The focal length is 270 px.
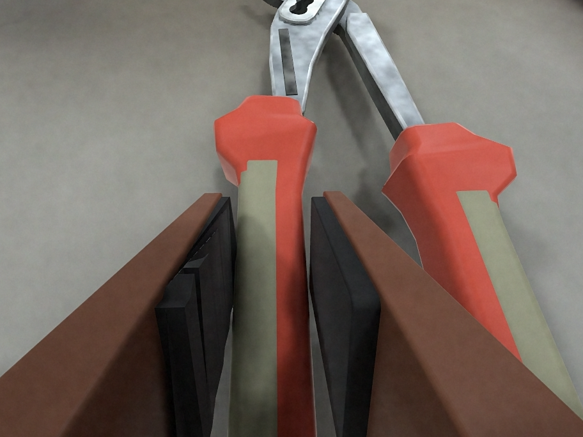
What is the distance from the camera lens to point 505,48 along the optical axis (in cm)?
15.3

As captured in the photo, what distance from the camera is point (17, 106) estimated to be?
10.6cm

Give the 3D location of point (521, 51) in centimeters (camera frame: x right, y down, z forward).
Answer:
(13.4, -10.1, 15.4)

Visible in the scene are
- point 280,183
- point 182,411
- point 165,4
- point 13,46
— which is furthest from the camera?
point 165,4

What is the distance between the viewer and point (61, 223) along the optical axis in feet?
0.30

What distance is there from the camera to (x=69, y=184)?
0.315ft

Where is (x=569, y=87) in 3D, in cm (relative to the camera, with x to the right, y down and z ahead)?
(14.7, -7.2, 14.4)

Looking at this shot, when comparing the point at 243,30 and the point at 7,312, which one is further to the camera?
the point at 243,30

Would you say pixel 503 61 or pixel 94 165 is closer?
pixel 94 165

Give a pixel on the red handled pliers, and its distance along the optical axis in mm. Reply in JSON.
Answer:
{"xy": [463, 248], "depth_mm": 68}

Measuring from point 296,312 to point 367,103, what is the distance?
0.11m

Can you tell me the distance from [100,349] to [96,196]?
0.10 meters

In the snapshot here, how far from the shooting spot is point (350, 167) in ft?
0.37

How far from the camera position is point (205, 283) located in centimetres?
3.8

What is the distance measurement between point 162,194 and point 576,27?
26.9 centimetres

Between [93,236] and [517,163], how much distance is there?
6.84 inches

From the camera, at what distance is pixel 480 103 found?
133 mm

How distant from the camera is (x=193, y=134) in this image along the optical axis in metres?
0.11
